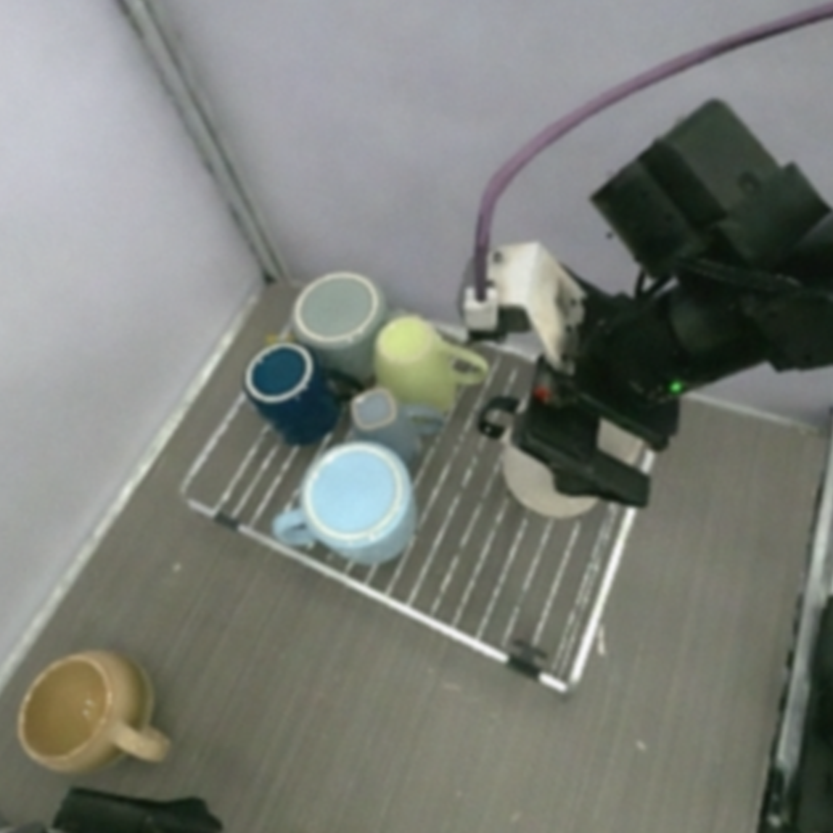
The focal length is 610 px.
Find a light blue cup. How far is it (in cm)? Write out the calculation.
Location: (371, 506)
Opposite edges: (301, 485), (417, 516)
Size in pixels = √((417 - 301)² + (516 - 485)²) = 120 px
Actual size ≈ 11.0 cm
Depth = focal length × actual size / size in pixels = 610 × 11.0 / 120 = 55.9 cm
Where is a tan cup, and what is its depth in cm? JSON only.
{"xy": [96, 717], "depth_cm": 61.0}
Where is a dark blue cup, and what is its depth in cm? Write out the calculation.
Location: (294, 374)
Opposite edges: (251, 357), (335, 422)
Size in pixels = √((335 - 251)² + (422 - 357)²) = 106 px
Actual size ≈ 11.3 cm
Depth = focal length × actual size / size in pixels = 610 × 11.3 / 106 = 65.0 cm
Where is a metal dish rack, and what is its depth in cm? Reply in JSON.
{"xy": [527, 657], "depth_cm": 50.5}
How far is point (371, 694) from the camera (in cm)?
58.7
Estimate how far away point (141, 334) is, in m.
0.729
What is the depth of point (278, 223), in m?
0.824
